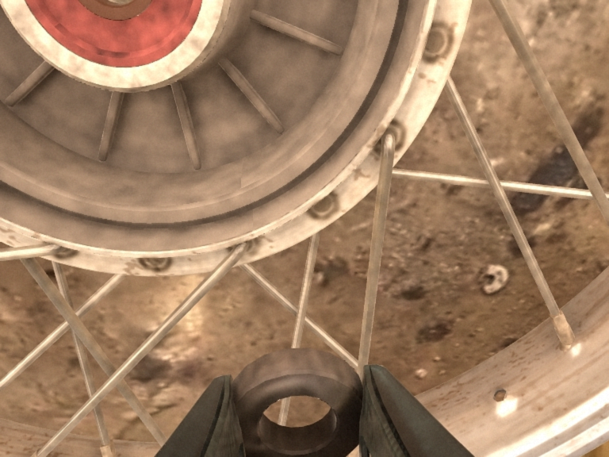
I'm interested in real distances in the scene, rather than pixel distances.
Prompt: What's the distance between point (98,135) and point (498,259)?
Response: 186 millimetres.

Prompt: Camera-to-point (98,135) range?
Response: 148 millimetres.

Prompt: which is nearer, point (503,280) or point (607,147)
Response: Point (607,147).

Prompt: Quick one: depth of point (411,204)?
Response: 223 millimetres.

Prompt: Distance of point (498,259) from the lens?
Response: 244 millimetres.

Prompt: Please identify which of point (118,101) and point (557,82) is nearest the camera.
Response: Point (118,101).

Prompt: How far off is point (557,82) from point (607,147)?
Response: 40 millimetres.

